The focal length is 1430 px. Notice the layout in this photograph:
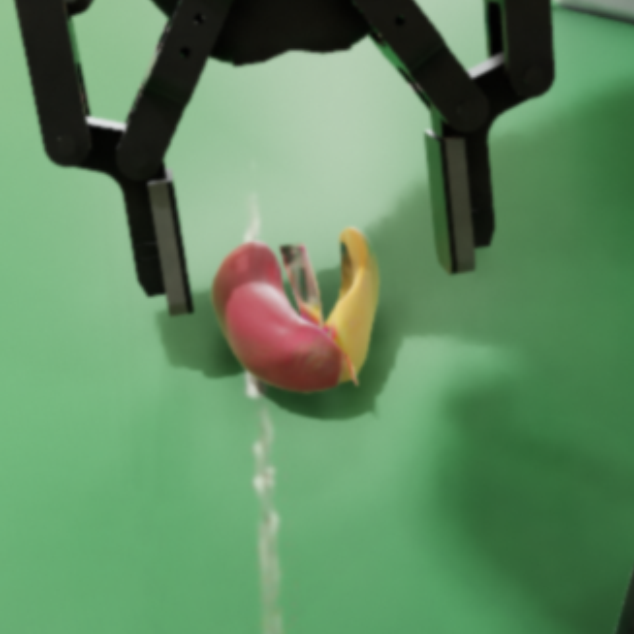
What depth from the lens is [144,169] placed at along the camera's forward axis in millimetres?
370

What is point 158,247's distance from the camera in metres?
0.380

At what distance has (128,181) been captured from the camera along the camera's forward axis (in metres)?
0.375

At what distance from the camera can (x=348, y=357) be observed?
374 mm

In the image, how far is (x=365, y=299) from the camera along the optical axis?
388mm

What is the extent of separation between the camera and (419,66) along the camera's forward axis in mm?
370

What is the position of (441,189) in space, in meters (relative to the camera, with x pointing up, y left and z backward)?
(0.034, -0.033, -0.386)

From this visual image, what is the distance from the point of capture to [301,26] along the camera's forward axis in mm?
366

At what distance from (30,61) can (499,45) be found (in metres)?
0.127

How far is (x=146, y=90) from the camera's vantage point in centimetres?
36.4

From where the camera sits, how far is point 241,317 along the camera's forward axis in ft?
1.240

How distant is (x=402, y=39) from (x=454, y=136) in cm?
3.3

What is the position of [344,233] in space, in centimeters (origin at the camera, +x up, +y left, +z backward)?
(2.4, -0.8, -40.9)

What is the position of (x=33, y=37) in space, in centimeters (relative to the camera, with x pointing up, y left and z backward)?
(7.1, 7.2, -35.8)

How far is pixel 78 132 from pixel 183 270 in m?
0.046

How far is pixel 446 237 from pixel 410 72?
0.153 ft
